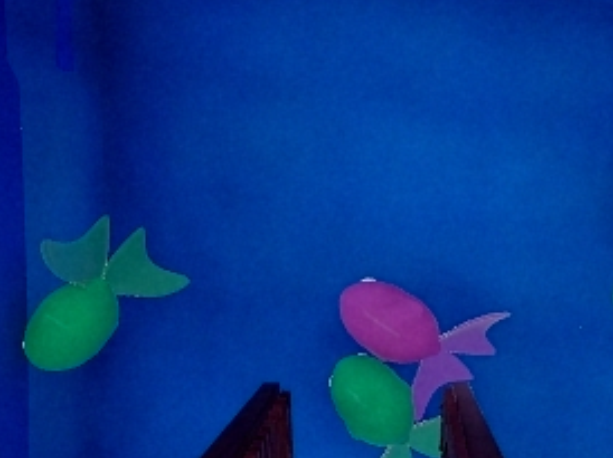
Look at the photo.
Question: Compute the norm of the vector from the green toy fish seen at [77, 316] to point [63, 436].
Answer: roughly 47 mm

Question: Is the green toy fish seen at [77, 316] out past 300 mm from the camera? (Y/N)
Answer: N

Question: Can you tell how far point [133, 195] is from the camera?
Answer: roughly 166 mm

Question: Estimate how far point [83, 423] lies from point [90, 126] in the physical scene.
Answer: roughly 81 mm

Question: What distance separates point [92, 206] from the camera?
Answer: roughly 164 mm

